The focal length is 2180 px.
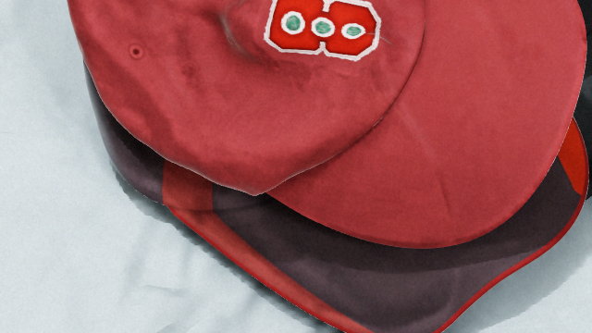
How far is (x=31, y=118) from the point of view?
101.8 cm

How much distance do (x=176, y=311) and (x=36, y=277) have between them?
66 millimetres

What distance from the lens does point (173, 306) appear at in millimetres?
977

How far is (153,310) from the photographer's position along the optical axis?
97.6 cm

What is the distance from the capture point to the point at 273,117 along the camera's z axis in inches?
36.61

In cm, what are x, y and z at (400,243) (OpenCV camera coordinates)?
(4.6, 3.4, 95.6)

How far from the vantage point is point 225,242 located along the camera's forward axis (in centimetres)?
98.6

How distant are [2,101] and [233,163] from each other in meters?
0.145

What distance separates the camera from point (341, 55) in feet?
3.015

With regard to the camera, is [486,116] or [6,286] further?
[6,286]

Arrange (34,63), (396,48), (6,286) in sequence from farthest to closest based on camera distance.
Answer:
(34,63), (6,286), (396,48)

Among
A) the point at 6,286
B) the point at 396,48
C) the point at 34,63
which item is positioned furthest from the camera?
the point at 34,63

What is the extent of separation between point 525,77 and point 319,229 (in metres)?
0.121

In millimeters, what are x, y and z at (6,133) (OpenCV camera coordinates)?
(-135, -15, 1017)

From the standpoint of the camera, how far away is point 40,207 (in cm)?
100.2

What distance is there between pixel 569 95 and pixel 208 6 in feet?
0.531

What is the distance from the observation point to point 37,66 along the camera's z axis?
1050 mm

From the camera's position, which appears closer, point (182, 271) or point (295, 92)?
point (295, 92)

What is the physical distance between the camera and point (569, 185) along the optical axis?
3.221ft

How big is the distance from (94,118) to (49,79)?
32 millimetres

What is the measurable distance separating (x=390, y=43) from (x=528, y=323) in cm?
15.2

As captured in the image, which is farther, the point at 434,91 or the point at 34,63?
the point at 34,63

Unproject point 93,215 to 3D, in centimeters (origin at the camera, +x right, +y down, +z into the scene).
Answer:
(-9.3, 2.2, 100.6)
